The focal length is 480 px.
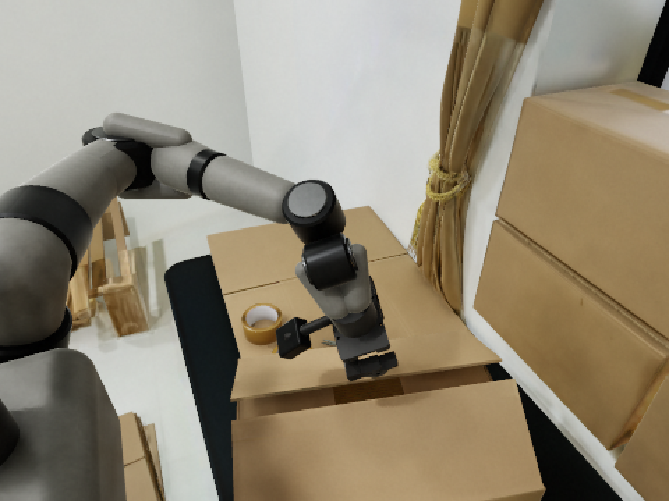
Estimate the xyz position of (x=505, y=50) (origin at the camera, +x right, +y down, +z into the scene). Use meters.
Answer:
(0.297, -0.347, 0.825)

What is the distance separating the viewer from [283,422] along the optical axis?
0.660 metres

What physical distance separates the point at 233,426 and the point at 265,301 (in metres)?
0.622

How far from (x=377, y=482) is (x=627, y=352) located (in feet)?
1.465

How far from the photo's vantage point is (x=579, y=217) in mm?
779

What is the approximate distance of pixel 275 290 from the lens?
1.303 metres

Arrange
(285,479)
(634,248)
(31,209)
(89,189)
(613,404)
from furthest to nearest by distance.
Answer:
(613,404)
(634,248)
(285,479)
(89,189)
(31,209)

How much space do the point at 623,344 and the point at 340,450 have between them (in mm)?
477

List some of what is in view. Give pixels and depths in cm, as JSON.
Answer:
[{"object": "closed cardboard box", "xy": [600, 194], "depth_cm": 73.2}]

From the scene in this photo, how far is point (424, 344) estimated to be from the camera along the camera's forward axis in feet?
2.682

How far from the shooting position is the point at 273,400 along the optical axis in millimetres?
763

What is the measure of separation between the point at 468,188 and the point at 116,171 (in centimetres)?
75.7

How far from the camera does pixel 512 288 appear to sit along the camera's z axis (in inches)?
38.63

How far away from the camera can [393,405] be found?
0.672 meters

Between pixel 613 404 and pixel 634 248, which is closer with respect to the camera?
pixel 634 248

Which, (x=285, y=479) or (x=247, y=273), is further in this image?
(x=247, y=273)

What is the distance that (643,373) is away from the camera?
723 millimetres

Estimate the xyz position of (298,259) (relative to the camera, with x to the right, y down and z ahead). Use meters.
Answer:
(-0.102, 0.027, 1.410)
